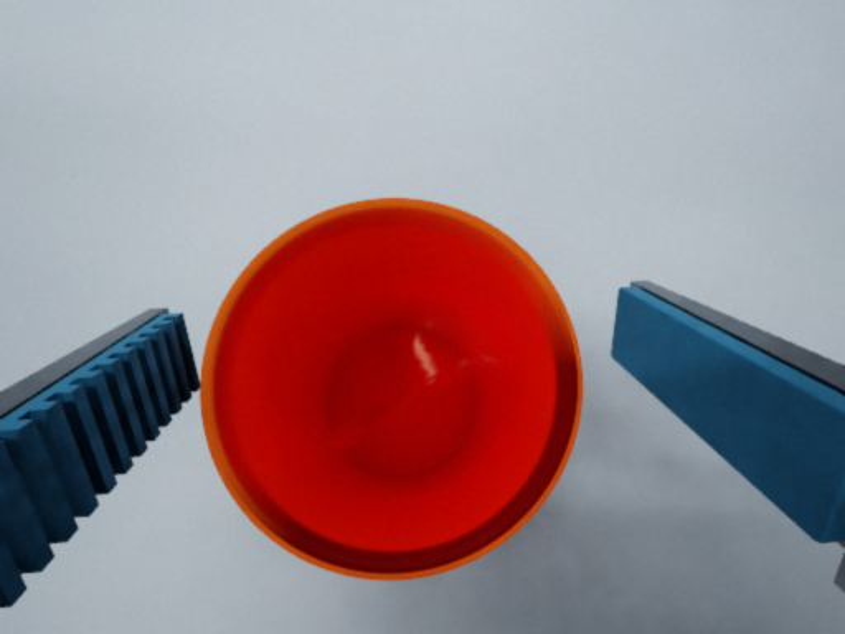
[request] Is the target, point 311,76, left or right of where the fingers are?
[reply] left
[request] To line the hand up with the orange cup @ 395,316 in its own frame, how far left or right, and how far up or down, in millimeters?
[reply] left 3 and down 15
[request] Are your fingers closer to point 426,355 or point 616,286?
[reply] point 426,355
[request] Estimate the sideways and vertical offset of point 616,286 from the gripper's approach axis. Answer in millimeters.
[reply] right 83 and down 12
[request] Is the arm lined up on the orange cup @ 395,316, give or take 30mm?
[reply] Yes.
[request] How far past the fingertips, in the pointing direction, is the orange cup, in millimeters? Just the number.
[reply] 53
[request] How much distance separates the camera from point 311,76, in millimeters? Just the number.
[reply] 189
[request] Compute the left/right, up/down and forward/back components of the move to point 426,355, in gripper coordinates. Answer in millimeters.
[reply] right 8, down 32 and forward 58
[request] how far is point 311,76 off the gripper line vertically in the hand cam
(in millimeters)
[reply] up 68
